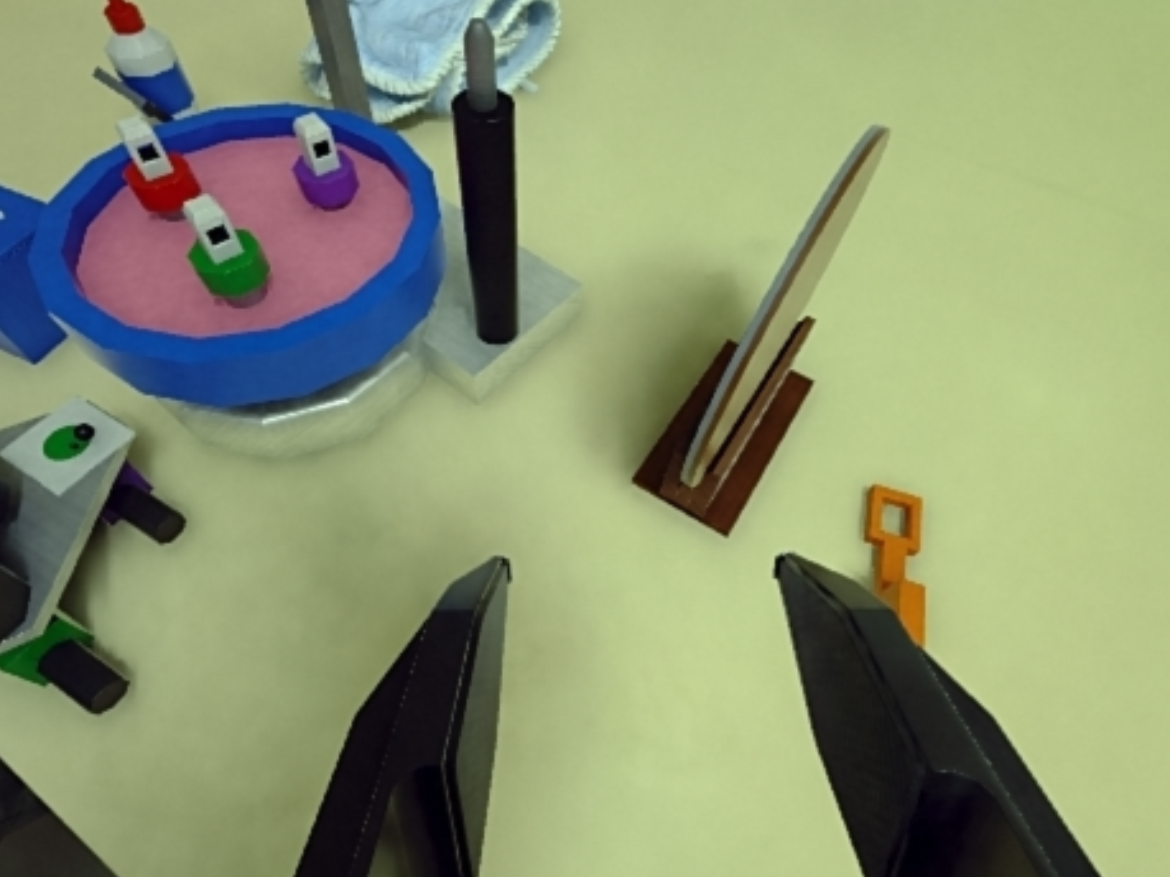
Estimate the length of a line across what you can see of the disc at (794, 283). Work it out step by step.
True size: about 12.8 cm
Edges: (685, 481), (883, 125)
Size in pixels = sqrt((883 - 685)^2 + (481 - 125)^2) = 407 px
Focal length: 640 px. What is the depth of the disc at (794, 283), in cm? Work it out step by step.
Depth = focal length * true size / size in pixels = 640 * 12.8 / 407 = 20.1 cm
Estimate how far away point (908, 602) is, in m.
0.25
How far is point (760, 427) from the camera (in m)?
0.31
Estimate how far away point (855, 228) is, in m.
0.41
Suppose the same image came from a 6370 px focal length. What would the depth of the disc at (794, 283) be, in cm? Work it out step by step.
Depth = focal length * true size / size in pixels = 6370 * 12.8 / 407 = 200.3 cm
